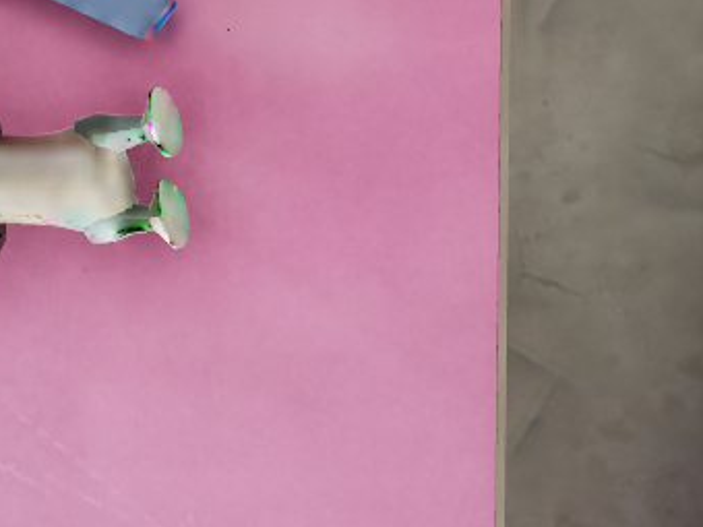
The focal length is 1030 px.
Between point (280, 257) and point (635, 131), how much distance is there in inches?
29.57

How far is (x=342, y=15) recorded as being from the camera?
204 mm

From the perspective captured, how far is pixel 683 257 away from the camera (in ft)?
2.969

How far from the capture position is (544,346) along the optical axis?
0.942 meters

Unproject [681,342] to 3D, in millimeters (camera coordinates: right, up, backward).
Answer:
(291, -69, -911)

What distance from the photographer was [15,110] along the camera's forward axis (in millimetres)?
224

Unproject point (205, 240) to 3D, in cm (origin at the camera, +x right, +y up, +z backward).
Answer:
(-3.1, 0.5, -21.6)

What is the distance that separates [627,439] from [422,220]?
0.781 metres

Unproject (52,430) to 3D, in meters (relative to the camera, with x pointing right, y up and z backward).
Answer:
(-0.067, -0.037, -0.229)

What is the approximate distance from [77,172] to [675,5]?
2.634ft

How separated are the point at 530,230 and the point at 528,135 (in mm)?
86

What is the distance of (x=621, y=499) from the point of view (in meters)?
0.936

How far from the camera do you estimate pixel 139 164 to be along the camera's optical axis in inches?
8.59

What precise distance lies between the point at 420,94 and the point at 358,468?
7.7cm

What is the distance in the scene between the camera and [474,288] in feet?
0.664

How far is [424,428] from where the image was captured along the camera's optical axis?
0.680 ft

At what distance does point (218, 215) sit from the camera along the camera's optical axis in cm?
21.5
